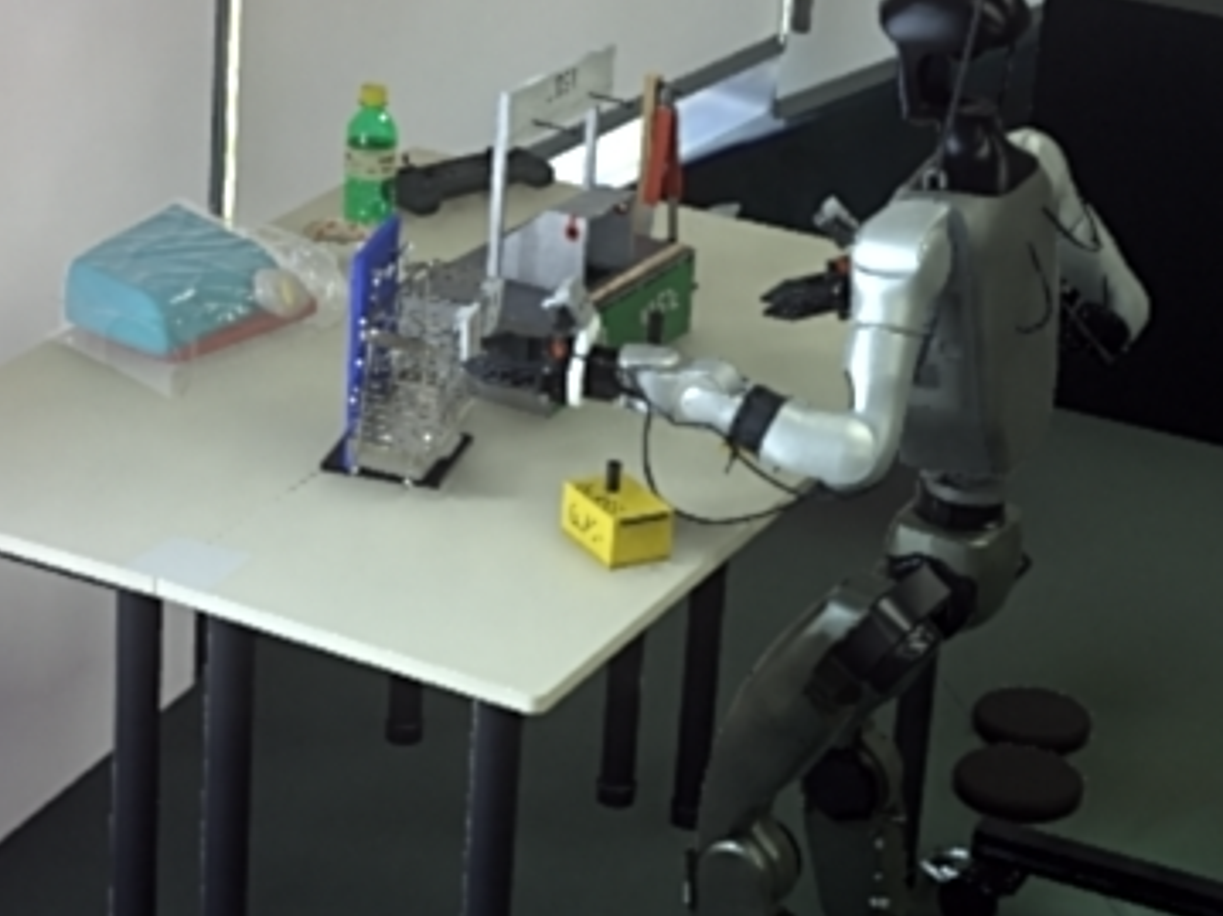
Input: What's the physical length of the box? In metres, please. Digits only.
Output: 0.12
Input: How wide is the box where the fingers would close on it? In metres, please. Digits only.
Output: 0.08
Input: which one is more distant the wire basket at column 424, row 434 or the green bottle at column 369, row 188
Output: green bottle
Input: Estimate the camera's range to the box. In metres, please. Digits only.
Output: 3.44
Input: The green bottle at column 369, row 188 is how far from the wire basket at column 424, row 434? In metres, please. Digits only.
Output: 0.68
